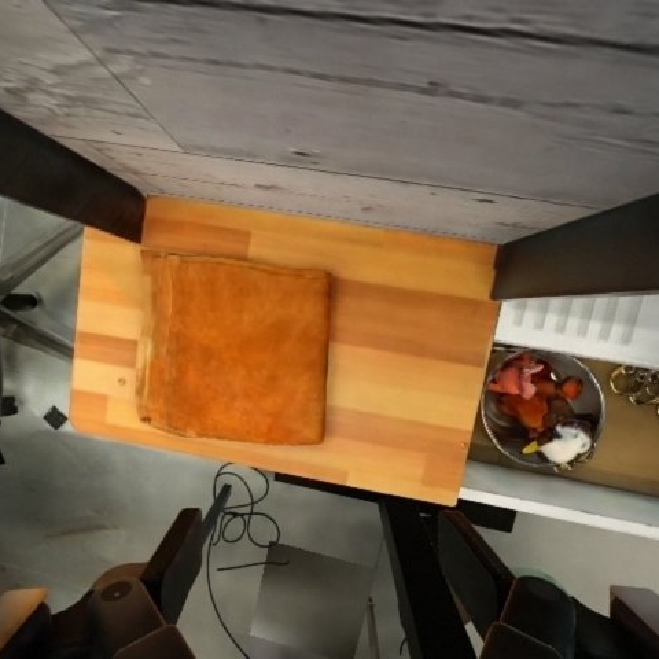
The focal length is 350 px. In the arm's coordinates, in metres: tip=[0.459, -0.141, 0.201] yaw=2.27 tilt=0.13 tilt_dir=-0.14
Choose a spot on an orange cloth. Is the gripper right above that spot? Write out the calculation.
Orange cloth: at (201, 341)
Where the gripper would land: (328, 389)
Gap right in the image ≈ -0.121 m
Gap up in the image ≈ 0.046 m
Image right, in the arm's axes = (cos(yaw), sin(yaw)) = (cos(2.27), sin(2.27)) = (-0.644, 0.765)
Image up, in the arm's axes = (-sin(yaw), cos(yaw)) = (-0.765, -0.644)
Move = gap right · image right + gap up · image up = -0.121 · (-0.644, 0.765) + 0.046 · (-0.765, -0.644) = (0.043, -0.122) m
Goal = tip + move = (0.459, -0.141) + (0.043, -0.122) = (0.502, -0.263) m
Length of the move = √(0.043² + (-0.122)²) = 0.129 m
Lined up (within 0.02 m)? 0.129 ≥ 0.02, so no
